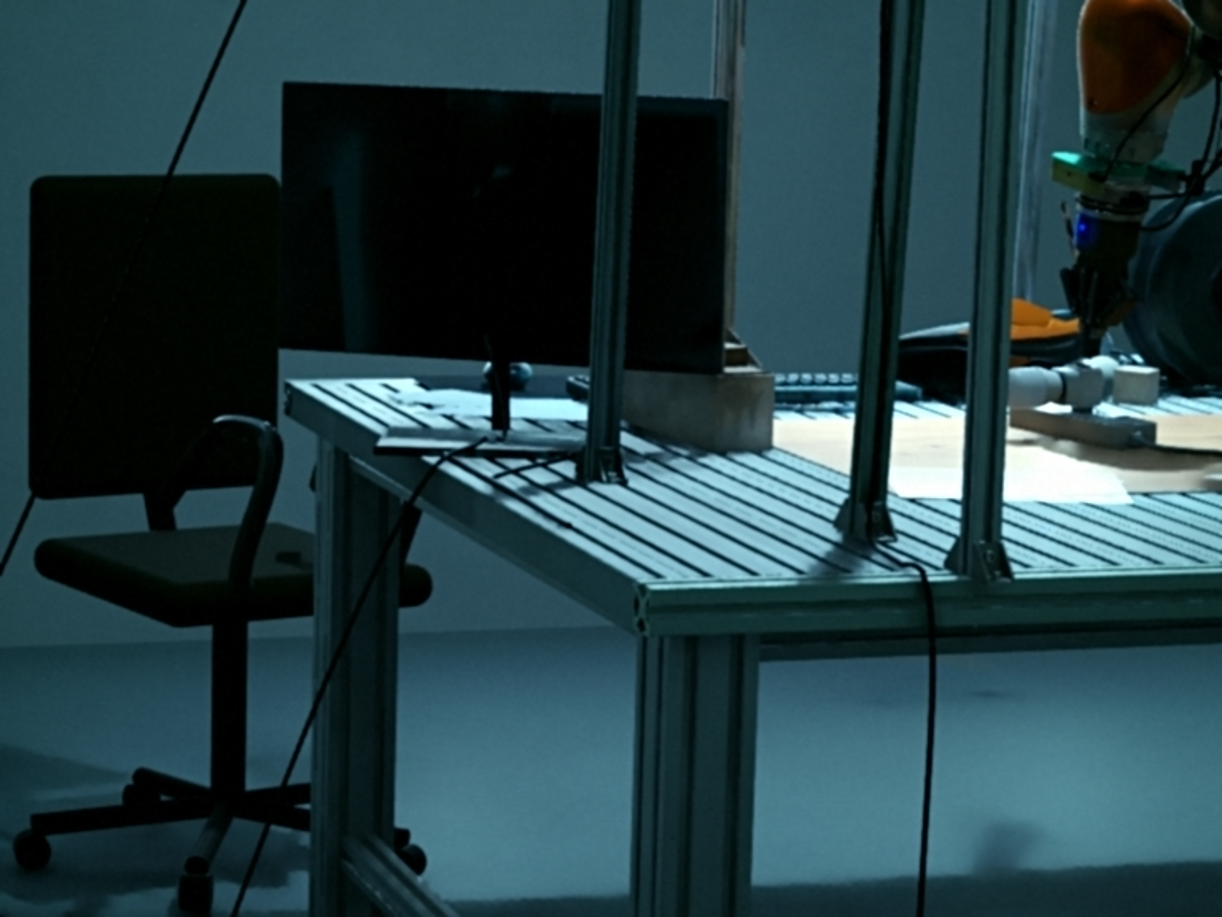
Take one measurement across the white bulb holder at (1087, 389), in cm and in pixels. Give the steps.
Actual size ≈ 5.9 cm
Opposite edges: (1077, 364), (1077, 412)
Apparent size = 412 - 364 = 48 px
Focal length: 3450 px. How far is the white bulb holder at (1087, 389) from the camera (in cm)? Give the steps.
Distance = focal length · actual size / apparent size = 3450 · 5.9 / 48 = 424.1 cm
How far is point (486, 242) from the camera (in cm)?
395.3
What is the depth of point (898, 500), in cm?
360.4
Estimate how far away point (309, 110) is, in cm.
400.0
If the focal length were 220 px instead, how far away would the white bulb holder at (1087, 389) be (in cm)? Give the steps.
Distance = focal length · actual size / apparent size = 220 · 5.9 / 48 = 27.0 cm
